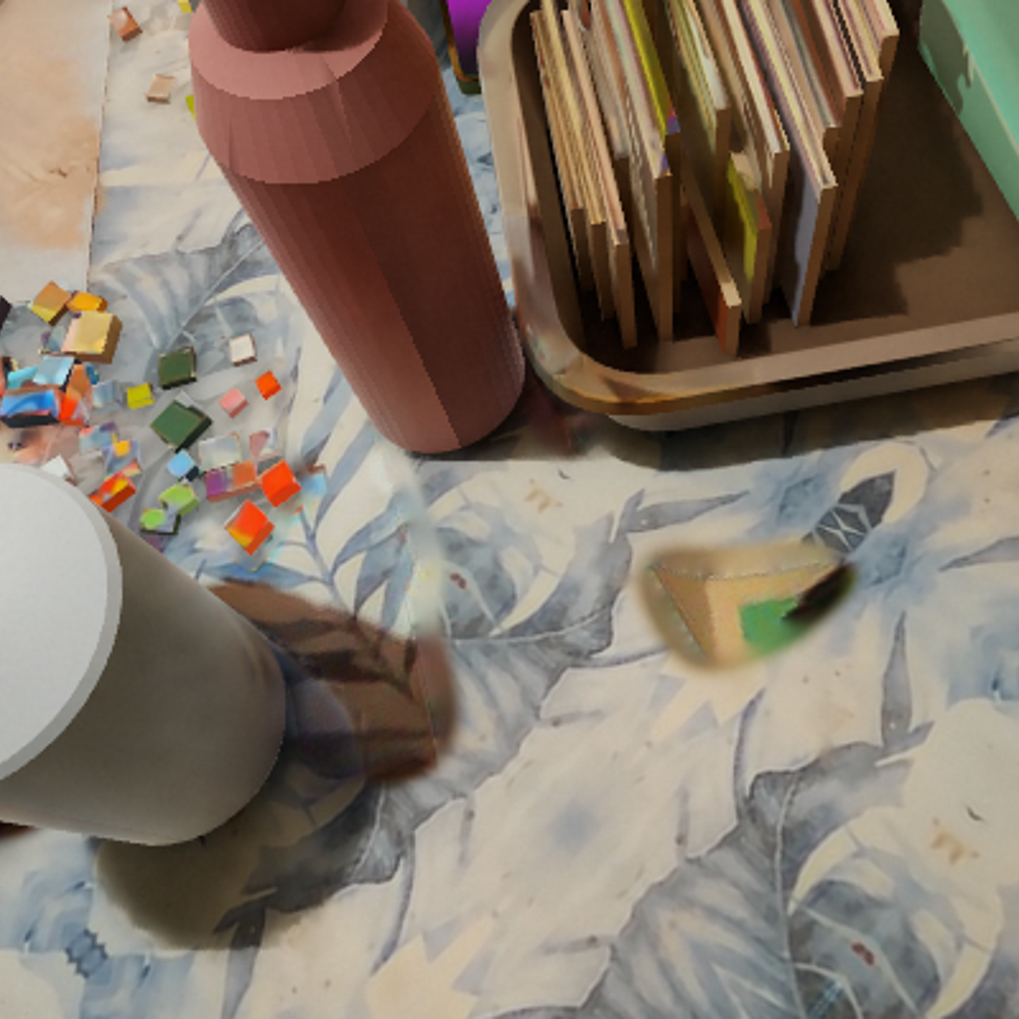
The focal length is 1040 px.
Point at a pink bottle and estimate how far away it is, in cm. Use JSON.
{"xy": [357, 121], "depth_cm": 30.2}
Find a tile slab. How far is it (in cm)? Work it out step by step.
Location: (579, 245)
Edge pixels: (535, 13), (591, 290)
Size in the image = sqrt((591 - 535)^2 + (290 - 13)^2) = 283 px
Real size: about 13.4 cm
Depth = focal length * real size / size in the image = 1040 * 13.4 / 283 = 49.2 cm
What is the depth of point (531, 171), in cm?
46.6
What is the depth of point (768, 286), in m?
0.48
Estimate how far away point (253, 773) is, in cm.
41.5
